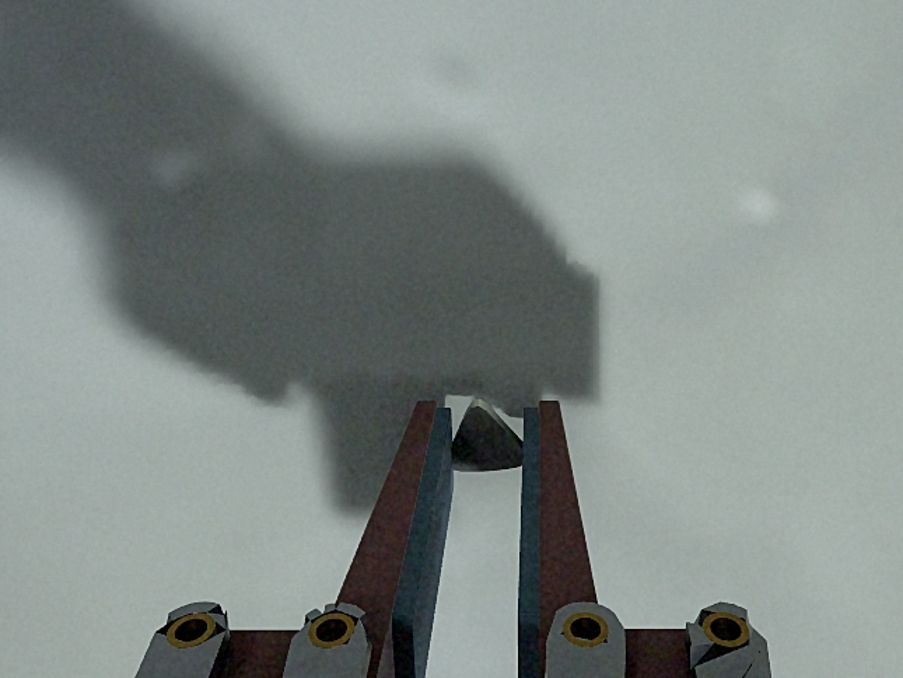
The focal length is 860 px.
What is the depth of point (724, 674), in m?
0.11
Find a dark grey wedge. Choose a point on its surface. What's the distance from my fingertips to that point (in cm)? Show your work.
Where the fingertips would meet: at (487, 451), depth ~ 18.0 cm
Dark grey wedge: at (472, 454), depth ~ 17.8 cm
Forward = object depth - fingertip depth = 17.8 - 18.0 = -0.2 cm
Right of the fingertips ~ -0.3 cm
Down from the fingertips ~ 0.0 cm
Distance = sqrt(forward**2 + right**2 + down**2) = sqrt((-0.2)**2 + (-0.3)**2 + 0.0**2) = 0.4 cm
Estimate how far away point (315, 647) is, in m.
0.11
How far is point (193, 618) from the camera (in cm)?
11.5
